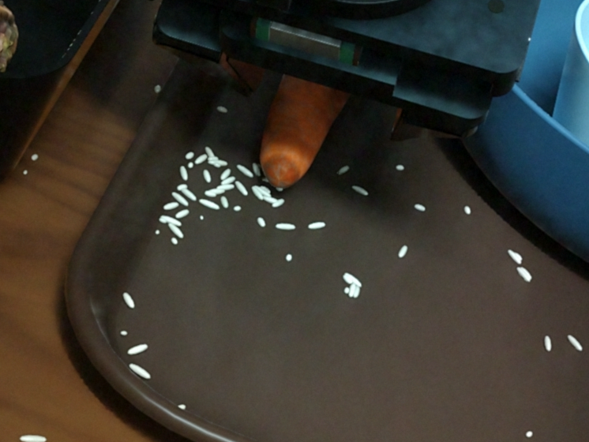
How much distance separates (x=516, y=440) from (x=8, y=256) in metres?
0.147

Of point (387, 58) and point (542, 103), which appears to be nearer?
point (387, 58)

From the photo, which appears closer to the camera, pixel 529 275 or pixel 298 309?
pixel 298 309

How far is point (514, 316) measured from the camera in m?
0.450

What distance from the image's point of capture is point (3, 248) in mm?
405

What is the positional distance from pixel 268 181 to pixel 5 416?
0.433ft

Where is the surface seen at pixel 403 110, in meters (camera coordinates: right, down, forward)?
(0.030, -0.031, 0.417)

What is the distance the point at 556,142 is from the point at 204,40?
0.374 feet

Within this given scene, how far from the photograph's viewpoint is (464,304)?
0.446m

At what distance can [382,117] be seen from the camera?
512 millimetres

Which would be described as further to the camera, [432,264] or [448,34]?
[432,264]

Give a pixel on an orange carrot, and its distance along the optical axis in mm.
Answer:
(293, 106), 463 mm

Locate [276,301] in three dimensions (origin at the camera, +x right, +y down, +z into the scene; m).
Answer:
(-0.005, 0.022, 0.419)

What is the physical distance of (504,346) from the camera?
437 mm

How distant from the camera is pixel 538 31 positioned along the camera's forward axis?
1.913ft

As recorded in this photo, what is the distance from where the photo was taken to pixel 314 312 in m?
0.420

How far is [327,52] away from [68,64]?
7.1cm

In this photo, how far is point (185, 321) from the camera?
0.400m
